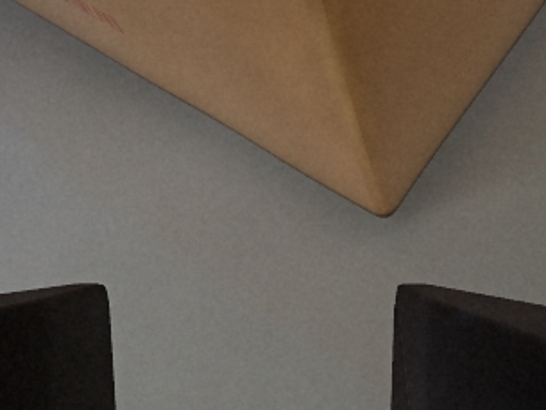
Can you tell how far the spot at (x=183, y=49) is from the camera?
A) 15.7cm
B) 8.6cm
A)

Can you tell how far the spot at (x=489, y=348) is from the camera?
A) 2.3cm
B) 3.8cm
B)

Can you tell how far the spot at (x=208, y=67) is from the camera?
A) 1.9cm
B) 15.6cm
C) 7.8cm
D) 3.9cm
B)

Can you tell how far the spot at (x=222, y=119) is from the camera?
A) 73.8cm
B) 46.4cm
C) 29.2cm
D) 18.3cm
D)

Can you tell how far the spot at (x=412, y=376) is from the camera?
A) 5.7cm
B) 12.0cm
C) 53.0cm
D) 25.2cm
A)

